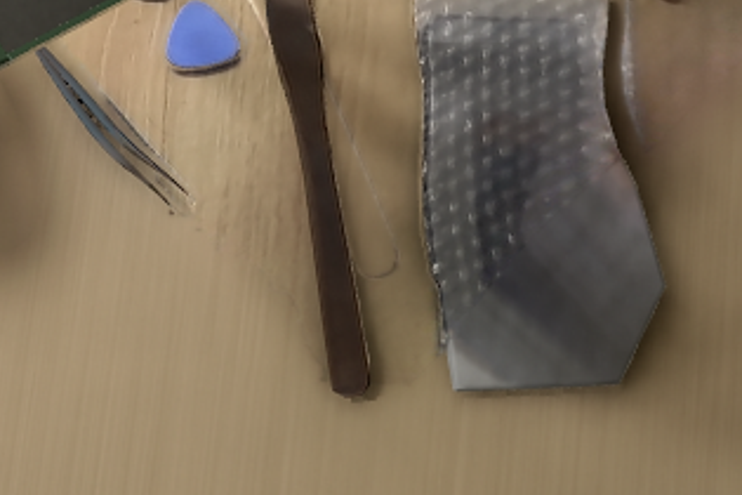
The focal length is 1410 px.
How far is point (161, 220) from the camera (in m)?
0.607
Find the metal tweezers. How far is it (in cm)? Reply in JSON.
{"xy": [48, 60], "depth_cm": 60.8}
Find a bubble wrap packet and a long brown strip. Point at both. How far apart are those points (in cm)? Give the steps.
Bubble wrap packet: at (535, 269), depth ~ 60.8 cm
Long brown strip: at (321, 192), depth ~ 61.4 cm
Gap in the image plane ~ 9.9 cm
Depth gap = 61.4 - 60.8 = 0.6 cm
Straight-line distance = sqrt(gap in the image plane**2 + depth gap**2) = sqrt(9.9**2 + 0.6**2) = 9.9 cm
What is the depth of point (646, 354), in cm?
62.2
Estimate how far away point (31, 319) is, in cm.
59.4
